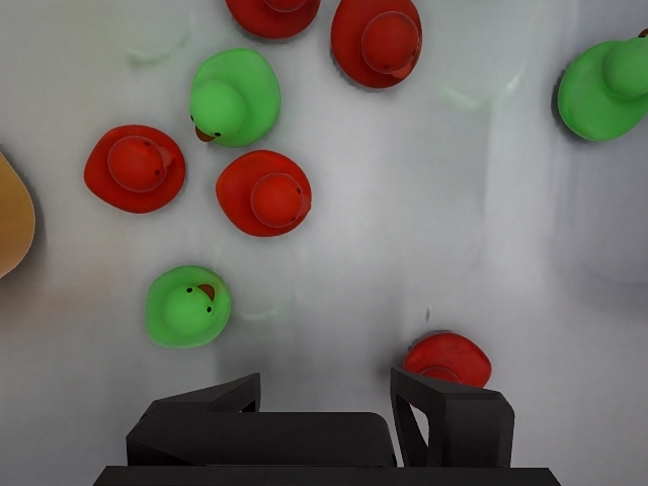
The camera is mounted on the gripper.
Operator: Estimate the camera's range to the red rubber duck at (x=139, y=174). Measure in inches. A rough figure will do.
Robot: Its depth is about 8 in.
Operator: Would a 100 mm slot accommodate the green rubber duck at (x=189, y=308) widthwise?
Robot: Yes.
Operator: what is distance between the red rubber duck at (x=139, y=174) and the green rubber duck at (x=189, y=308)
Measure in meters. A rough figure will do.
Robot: Just about 0.07 m.
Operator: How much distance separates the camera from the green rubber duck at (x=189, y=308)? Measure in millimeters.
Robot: Around 216 mm.
